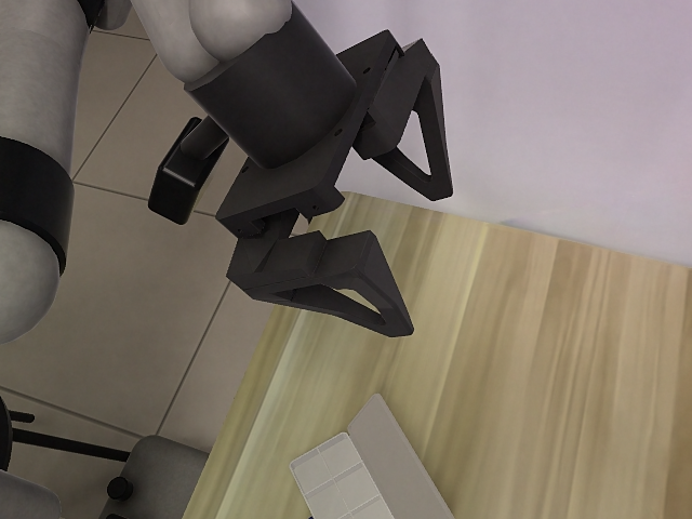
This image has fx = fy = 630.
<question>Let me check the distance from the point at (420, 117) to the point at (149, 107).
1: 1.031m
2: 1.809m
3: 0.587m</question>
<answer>2</answer>
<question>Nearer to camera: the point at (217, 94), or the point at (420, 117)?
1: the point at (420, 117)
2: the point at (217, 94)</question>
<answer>2</answer>
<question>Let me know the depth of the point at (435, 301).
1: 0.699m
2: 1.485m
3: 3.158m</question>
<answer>1</answer>
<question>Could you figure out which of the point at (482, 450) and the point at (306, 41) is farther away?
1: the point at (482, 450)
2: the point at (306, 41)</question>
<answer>1</answer>
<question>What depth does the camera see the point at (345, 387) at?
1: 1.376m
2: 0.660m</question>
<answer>2</answer>
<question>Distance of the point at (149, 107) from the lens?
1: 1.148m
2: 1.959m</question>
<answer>2</answer>
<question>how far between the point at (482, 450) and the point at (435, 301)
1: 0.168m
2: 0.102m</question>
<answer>1</answer>
